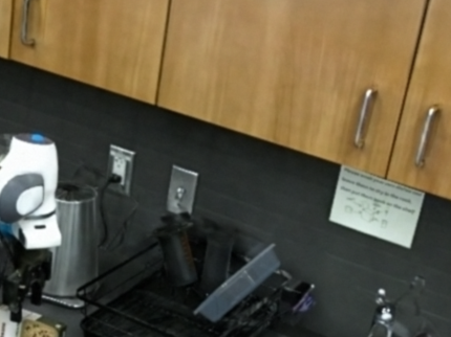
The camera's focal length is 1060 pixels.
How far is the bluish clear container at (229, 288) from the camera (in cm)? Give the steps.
Real span: about 19.7 cm
Opposite edges: (203, 315), (275, 255)
Apparent span = sqrt((275 - 203)^2 + (315 - 255)^2) = 94 px
Distance from the camera = focal length * real span / apparent span = 1060 * 19.7 / 94 = 222.1 cm
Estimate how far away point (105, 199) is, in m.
2.49
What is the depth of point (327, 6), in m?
1.76
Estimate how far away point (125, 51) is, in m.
1.98
